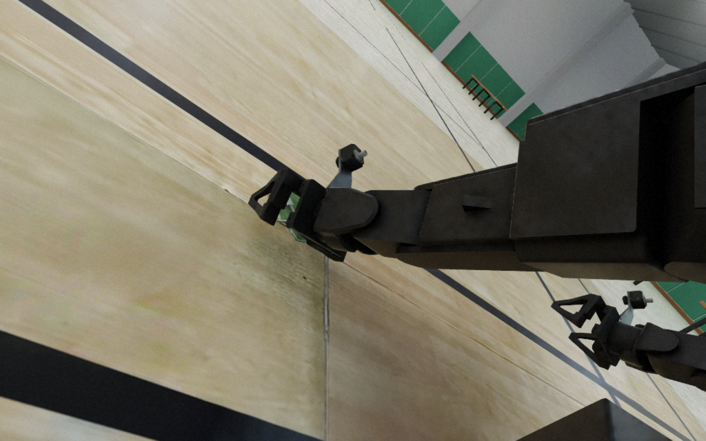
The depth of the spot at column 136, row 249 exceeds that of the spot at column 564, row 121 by 5.2 inches.
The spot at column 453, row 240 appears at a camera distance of 12.7 inches.
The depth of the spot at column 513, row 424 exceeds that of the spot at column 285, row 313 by 7.6 inches.
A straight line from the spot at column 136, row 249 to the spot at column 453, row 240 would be 11.9 inches long.
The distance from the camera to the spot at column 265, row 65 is 39.6 inches.
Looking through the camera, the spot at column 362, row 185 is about 36.1 inches away.
